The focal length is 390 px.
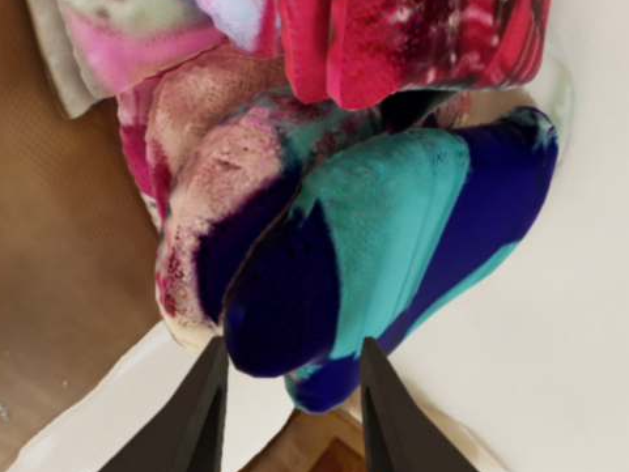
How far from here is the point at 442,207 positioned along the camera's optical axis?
6.62 inches

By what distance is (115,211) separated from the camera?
0.754 ft

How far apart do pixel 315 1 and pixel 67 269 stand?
8.54 inches

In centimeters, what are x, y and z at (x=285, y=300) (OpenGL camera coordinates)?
(-0.9, -2.1, -12.5)

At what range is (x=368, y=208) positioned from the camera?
126mm

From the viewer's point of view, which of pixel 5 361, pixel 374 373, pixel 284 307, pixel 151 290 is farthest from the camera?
pixel 151 290

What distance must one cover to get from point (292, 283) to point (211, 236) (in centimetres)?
3.2

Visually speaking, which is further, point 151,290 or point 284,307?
point 151,290

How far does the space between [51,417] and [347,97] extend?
1.059 feet

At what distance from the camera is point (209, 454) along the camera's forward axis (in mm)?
101

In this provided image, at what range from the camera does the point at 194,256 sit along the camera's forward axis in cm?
13.5

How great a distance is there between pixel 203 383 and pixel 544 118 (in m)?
0.22

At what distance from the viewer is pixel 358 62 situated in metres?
0.08

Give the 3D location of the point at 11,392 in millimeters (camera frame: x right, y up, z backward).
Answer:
(-217, -113, -206)

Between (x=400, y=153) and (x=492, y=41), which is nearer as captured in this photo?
(x=492, y=41)

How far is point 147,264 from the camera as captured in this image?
0.27m

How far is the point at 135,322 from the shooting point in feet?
0.92

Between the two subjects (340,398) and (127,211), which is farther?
(127,211)

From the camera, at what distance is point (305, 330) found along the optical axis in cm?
12.9

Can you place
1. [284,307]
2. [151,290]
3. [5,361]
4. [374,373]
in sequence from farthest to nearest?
1. [151,290]
2. [5,361]
3. [284,307]
4. [374,373]

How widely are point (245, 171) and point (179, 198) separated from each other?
0.091 ft

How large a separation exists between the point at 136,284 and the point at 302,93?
211mm

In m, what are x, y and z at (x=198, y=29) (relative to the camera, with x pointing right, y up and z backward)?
(-0.045, 0.082, -0.136)
